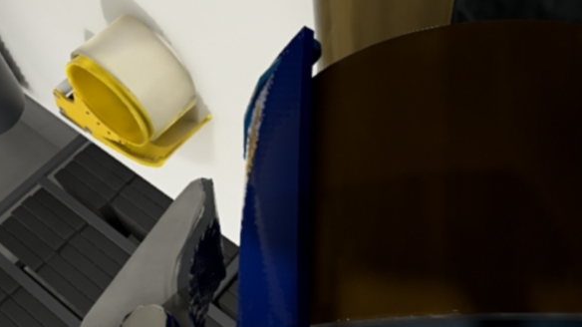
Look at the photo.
[request] please estimate depth for the clear tape roll located at (133,42)
[reply] about 0.35 m
[request] Distance from the end of the fingers to the yellow tape dispenser located at (92,109), please.
[reply] about 0.33 m
[request] How far is the clear tape roll located at (133,42) displaced sideways from the gripper fingers?
[reply] 0.12 m left
